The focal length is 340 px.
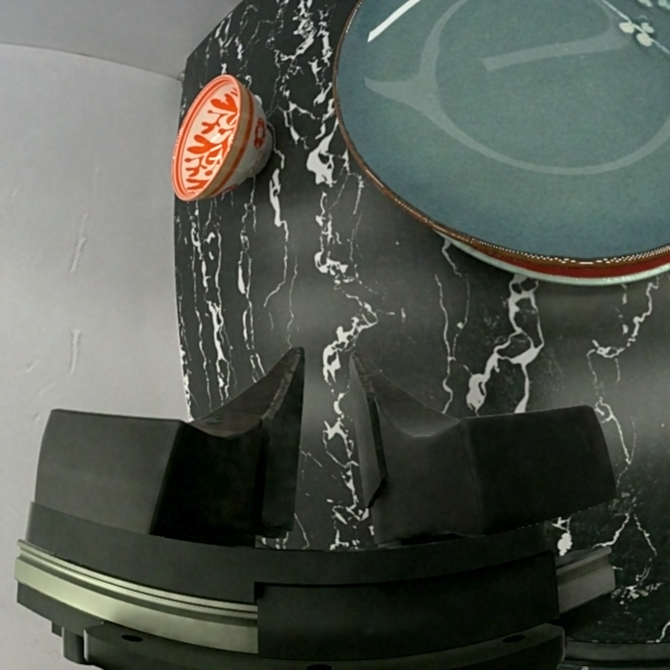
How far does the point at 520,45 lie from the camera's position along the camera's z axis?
104 millimetres

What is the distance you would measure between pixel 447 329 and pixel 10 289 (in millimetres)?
476

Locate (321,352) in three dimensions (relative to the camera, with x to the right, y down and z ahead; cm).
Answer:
(-1.0, 1.3, 24.8)

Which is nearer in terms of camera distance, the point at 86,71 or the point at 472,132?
the point at 472,132

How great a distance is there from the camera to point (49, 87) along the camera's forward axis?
11.00 inches

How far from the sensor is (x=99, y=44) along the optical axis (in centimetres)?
30.0

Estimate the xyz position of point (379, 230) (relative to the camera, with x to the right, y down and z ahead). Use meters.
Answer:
(0.028, -0.066, 0.210)

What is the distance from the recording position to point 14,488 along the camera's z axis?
26.0 cm

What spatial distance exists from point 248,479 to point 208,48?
554 mm

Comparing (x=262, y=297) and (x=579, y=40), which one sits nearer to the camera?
(x=579, y=40)

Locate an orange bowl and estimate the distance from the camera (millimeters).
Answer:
(208, 142), 282 millimeters

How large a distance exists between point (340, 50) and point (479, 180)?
10.9cm

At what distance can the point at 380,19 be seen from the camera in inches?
5.31

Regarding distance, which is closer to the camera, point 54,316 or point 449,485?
point 449,485

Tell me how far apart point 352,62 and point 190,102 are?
0.357 m

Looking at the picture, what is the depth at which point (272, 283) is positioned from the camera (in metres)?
0.277

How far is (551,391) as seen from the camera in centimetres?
15.1

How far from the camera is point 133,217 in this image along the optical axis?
0.414m
